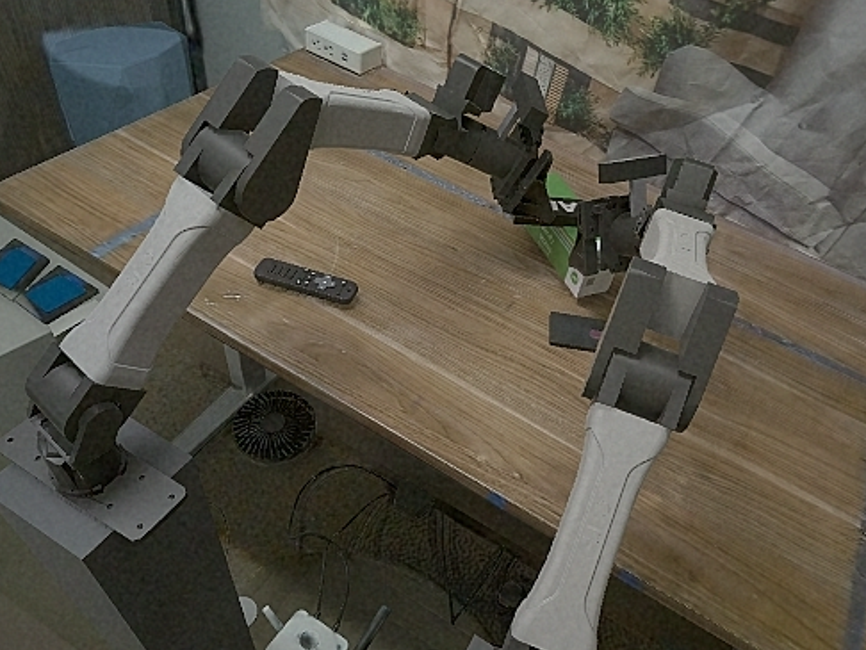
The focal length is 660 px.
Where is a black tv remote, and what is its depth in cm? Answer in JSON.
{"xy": [269, 268], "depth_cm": 89.9}
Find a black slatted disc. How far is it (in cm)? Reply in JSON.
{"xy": [277, 428], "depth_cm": 166.1}
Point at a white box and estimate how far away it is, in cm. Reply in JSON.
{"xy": [362, 48], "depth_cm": 130.4}
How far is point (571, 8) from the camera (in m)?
1.10
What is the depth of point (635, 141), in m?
1.21
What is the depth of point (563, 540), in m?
0.52
